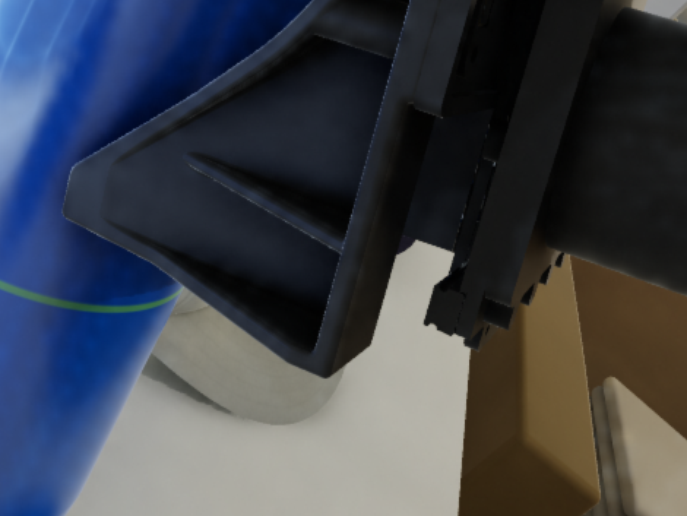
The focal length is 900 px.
what is distance of point (541, 307) to the camera
(1) 100.2 cm
(2) 213.2 cm
1
Of point (205, 231) and point (69, 309), which is a longer way from the camera?
(1) point (205, 231)
(2) point (69, 309)
2
Which is the far one, point (377, 258) or point (450, 249)?
(1) point (377, 258)
(2) point (450, 249)
2
Find the distance between point (640, 296) and point (450, 249).
(1) 242.1 cm
(2) 55.3 cm
(3) 115.7 cm
(4) 26.5 cm
3
Give me the depth of point (576, 48).
(1) 15.8 cm
(2) 7.4 cm
(3) 33.6 cm
1
How far does point (640, 296) lie from the point of view of this shot?
(1) 255.8 cm
(2) 133.3 cm
2
If you stretched a string from point (377, 258) straight to point (205, 231), how long would it be?
(1) 4.3 cm
(2) 6.9 cm
1
